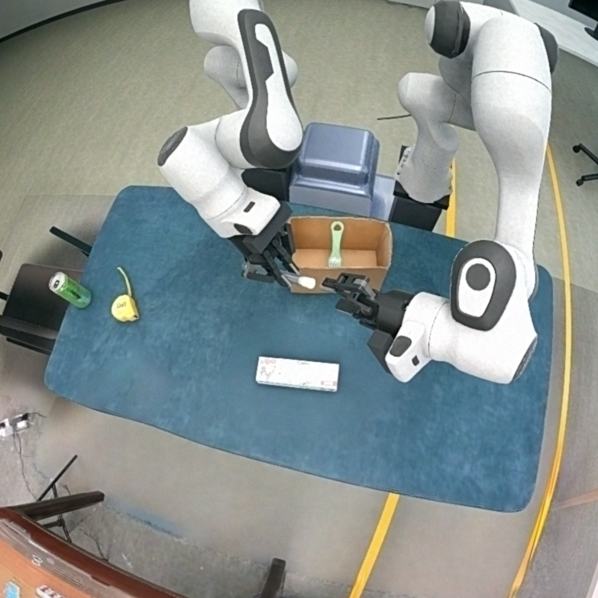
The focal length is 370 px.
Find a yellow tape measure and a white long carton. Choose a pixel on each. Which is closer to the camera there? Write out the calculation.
Yellow tape measure: pixel (127, 310), depth ~ 97.0 cm
White long carton: pixel (267, 371), depth ~ 87.8 cm
Depths: 87.8 < 97.0
Answer: white long carton
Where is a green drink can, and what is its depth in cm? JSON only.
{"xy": [60, 287], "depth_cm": 89.4}
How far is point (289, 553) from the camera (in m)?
1.48
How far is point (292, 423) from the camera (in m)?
0.89
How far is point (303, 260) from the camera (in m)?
0.97
